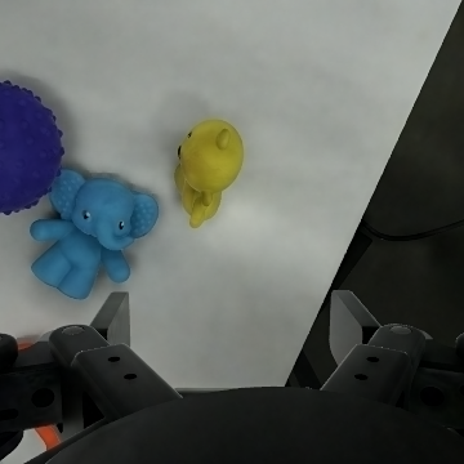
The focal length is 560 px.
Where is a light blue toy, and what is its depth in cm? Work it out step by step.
Pixel: (80, 245)
Edge pixels: (59, 291), (115, 180)
Apparent size = √((115 - 59)² + (291 - 180)²) = 124 px
True size ≈ 8.8 cm
Distance from the camera = focal length × true size / apparent size = 560 × 8.8 / 124 = 39.7 cm
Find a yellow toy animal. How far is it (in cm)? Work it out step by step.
Pixel: (206, 151)
Edge pixels: (177, 156), (229, 186)
Apparent size = √((229 - 177)² + (186 - 156)²) = 60 px
True size ≈ 3.7 cm
Distance from the camera = focal length × true size / apparent size = 560 × 3.7 / 60 = 34.5 cm
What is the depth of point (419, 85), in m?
0.40
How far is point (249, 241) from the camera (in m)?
0.42
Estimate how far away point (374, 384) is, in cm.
10.1
